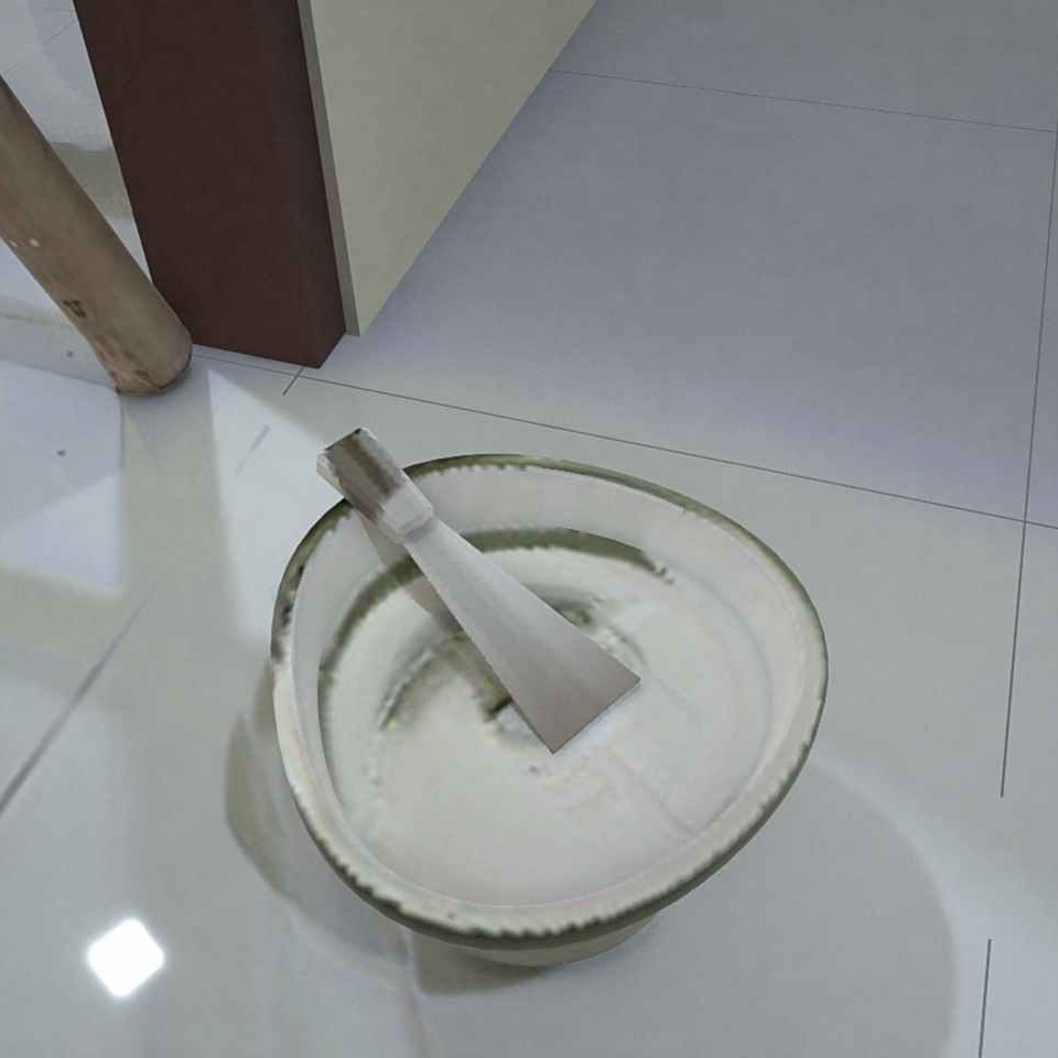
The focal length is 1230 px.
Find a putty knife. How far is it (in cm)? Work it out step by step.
Location: (556, 705)
Opposite edges: (354, 431), (596, 717)
Size in the image = √((596 − 354)² + (717 − 431)²) = 375 px
Real size ≈ 17.9 cm
Depth = focal length × real size / size in the image = 1230 × 17.9 / 375 = 58.7 cm
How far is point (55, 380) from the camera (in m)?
0.899
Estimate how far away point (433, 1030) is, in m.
0.559
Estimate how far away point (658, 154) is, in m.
1.088
